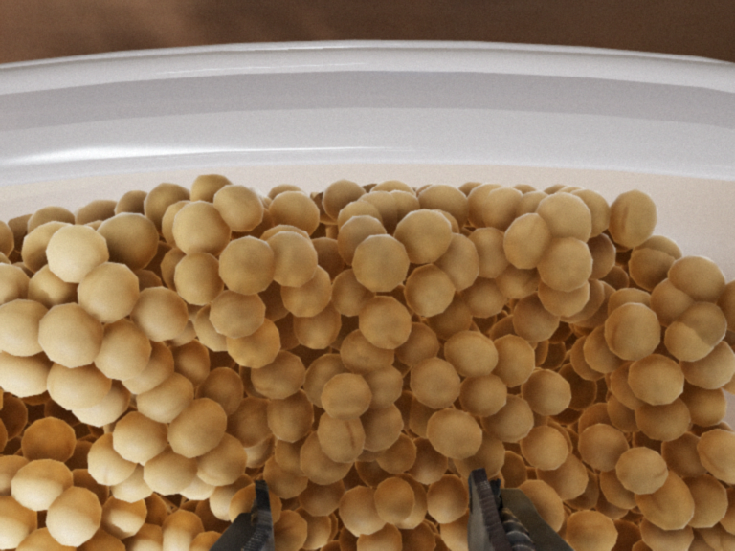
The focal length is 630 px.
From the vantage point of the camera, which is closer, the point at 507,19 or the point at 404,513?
the point at 404,513

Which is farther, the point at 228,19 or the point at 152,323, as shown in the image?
the point at 228,19

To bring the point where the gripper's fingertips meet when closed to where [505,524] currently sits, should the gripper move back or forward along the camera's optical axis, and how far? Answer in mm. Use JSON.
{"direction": "back", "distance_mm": 20}

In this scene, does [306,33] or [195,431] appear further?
[306,33]

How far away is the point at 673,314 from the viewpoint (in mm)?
81

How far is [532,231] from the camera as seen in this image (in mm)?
77

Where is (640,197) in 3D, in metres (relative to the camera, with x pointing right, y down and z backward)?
(0.034, -0.010, -0.079)

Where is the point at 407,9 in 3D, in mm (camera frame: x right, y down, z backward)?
(7, -50, -117)

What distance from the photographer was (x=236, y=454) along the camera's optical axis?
0.270 ft

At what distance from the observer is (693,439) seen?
0.283ft

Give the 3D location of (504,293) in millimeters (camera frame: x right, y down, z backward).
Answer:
(18, 2, -84)

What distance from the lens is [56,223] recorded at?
0.078m

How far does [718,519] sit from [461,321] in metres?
0.043

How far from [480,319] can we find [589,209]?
0.022 m

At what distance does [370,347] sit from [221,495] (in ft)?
0.106

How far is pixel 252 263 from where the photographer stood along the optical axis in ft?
0.233

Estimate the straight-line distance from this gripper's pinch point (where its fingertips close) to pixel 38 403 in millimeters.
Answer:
53

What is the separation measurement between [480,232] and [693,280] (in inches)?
1.08

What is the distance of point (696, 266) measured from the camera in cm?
8.0

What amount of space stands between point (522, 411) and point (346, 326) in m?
0.027

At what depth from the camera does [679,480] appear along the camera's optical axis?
0.085 m

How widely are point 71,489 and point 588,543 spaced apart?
0.071 meters

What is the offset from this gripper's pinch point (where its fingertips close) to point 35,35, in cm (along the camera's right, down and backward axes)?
(-6.2, -8.2, -2.5)

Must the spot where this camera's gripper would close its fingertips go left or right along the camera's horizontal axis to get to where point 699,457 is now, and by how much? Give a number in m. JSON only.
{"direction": "right", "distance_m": 0.044}

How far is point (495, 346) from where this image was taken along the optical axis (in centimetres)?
8.6
